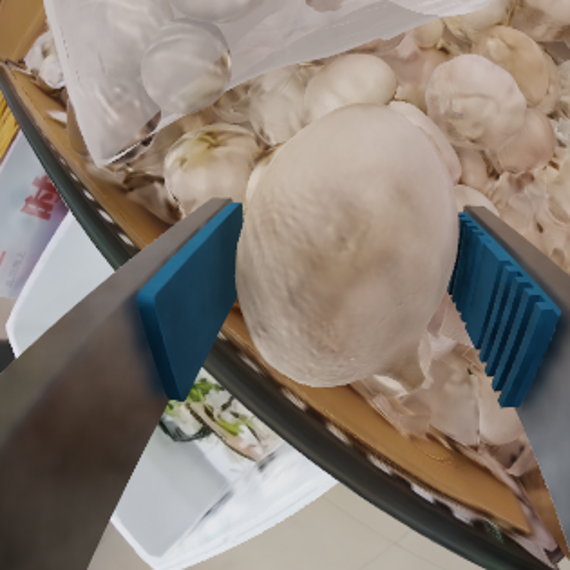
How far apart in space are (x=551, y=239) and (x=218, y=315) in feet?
0.641

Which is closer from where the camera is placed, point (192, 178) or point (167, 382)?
point (167, 382)

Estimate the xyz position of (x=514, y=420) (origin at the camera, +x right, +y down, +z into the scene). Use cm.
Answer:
(13.2, 8.6, 16.4)

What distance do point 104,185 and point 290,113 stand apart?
4.97 inches

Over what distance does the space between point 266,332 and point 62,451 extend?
5.0 centimetres

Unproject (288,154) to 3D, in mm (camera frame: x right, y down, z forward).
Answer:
(0, -24, 60)

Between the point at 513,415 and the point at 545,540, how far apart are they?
79 millimetres

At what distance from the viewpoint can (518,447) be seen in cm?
17.9

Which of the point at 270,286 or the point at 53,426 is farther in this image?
the point at 270,286

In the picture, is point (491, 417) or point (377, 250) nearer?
point (377, 250)

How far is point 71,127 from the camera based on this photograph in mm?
154

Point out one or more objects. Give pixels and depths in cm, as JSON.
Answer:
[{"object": "garlic bulb", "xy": [351, 274], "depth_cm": 5.8}]

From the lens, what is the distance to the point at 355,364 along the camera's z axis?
7.2 centimetres

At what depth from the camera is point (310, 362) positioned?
0.244 ft

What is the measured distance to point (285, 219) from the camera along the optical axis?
0.195 feet

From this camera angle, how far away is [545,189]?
164mm

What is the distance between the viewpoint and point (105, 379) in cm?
3.9

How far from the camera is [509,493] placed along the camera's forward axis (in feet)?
0.473
